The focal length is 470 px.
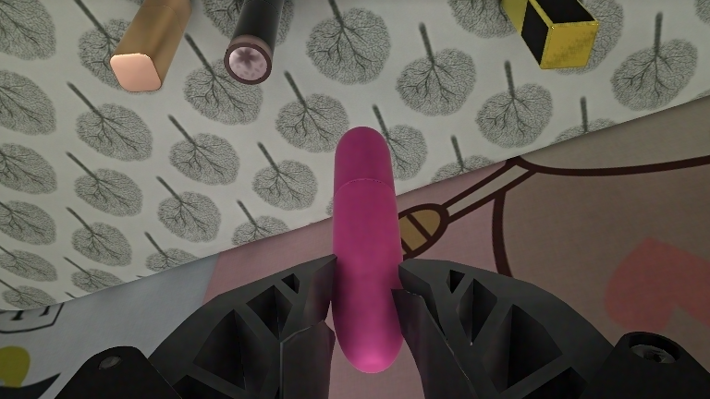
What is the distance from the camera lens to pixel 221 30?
277 mm

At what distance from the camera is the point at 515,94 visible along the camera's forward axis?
12.38 inches

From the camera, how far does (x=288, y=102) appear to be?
1.031 feet

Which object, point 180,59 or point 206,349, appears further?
point 180,59

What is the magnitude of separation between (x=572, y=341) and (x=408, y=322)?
0.126ft

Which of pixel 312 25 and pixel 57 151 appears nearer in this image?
pixel 312 25

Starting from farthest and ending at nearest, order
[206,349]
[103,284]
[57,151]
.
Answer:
[103,284]
[57,151]
[206,349]

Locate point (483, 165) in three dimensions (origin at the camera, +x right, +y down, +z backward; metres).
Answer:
(0.097, -0.025, -0.355)

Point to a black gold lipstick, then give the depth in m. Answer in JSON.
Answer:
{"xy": [519, 8], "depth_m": 0.239}

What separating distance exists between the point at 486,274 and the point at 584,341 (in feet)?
0.097

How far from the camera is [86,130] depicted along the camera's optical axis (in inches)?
12.84

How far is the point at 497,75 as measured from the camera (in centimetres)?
30.4

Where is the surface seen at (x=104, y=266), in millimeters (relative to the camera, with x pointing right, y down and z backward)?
(-226, 61, -424)

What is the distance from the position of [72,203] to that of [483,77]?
0.330 metres

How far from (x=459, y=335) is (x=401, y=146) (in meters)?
0.274

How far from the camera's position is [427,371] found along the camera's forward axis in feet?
0.270

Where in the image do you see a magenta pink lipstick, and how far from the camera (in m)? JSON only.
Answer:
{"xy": [355, 152], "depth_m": 0.144}

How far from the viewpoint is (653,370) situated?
0.055m

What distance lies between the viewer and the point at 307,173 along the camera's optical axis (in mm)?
359
